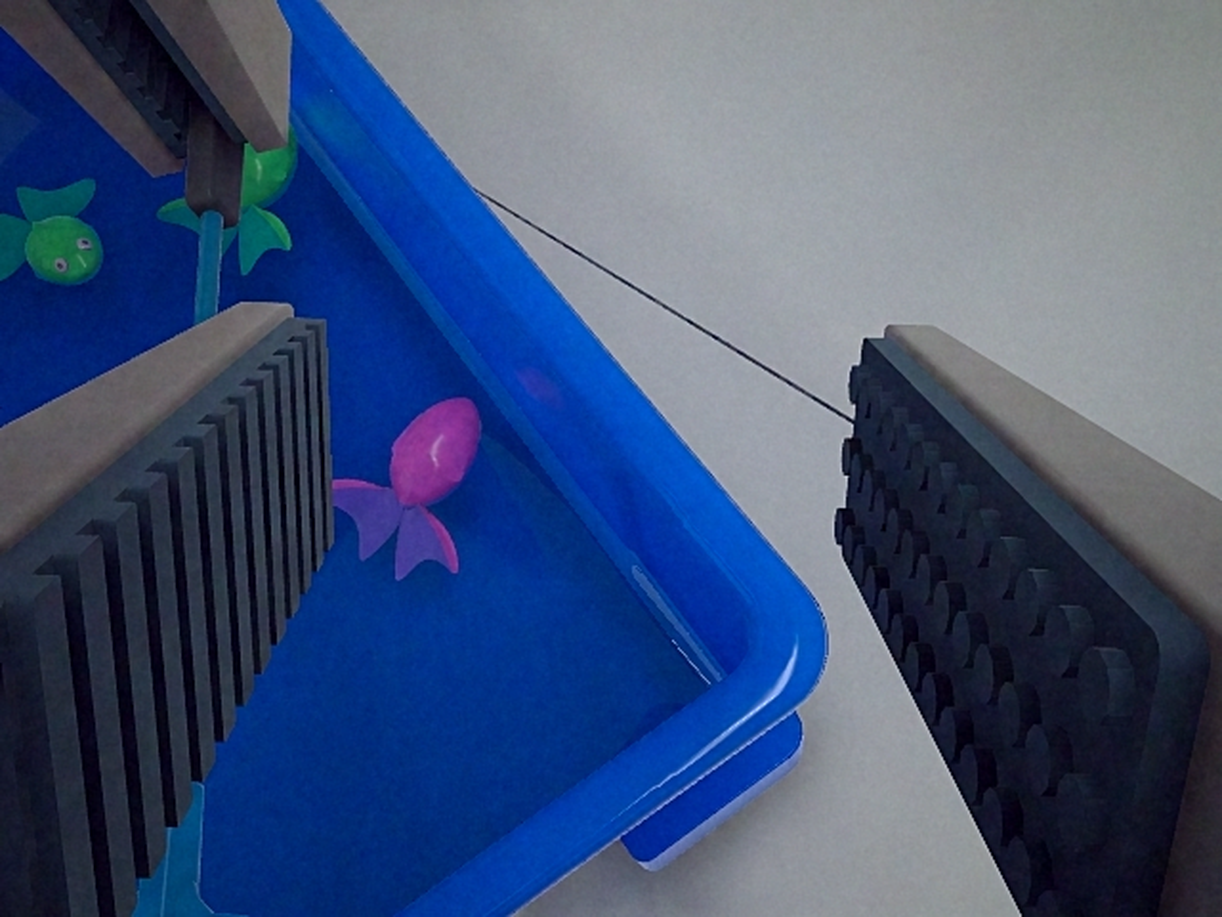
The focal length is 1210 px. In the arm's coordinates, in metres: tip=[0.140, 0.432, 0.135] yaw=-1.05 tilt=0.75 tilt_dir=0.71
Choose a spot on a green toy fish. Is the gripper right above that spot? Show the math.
Green toy fish: pixel (60, 245)
Spot straight below the gripper: (697, 741)
Offset right in the image ≈ -0.147 m
Offset up in the image ≈ 0.115 m
Image right, in the arm's axes = (cos(yaw), sin(yaw)) = (cos(-1.05), sin(-1.05)) = (0.498, -0.867)
Image up, in the arm's axes = (-sin(yaw), cos(yaw)) = (0.867, 0.498)
Move = offset right * image right + offset up * image up = -0.147 * (0.498, -0.867) + 0.115 * (0.867, 0.498) = (0.026, 0.185) m
Goal = tip + move = (0.140, 0.432) + (0.026, 0.185) = (0.166, 0.617) m
Distance to move = sqrt(0.026^2 + 0.185^2) = 0.187 m
Lined up (within 0.02 m)? 0.187 >= 0.02, so no
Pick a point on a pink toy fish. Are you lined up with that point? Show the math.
Pink toy fish: pixel (451, 446)
Spot straight below the gripper: (697, 741)
Offset right in the image ≈ -0.049 m
Offset up in the image ≈ 0.061 m
Image right, in the arm's axes = (cos(yaw), sin(yaw)) = (cos(-1.05), sin(-1.05)) = (0.498, -0.867)
Image up, in the arm's axes = (-sin(yaw), cos(yaw)) = (0.867, 0.498)
Move = offset right * image right + offset up * image up = -0.049 * (0.498, -0.867) + 0.061 * (0.867, 0.498) = (0.028, 0.073) m
Goal = tip + move = (0.140, 0.432) + (0.028, 0.073) = (0.168, 0.505) m
Distance to move = sqrt(0.028^2 + 0.073^2) = 0.078 m
Lined up (within 0.02 m)? 0.078 >= 0.02, so no
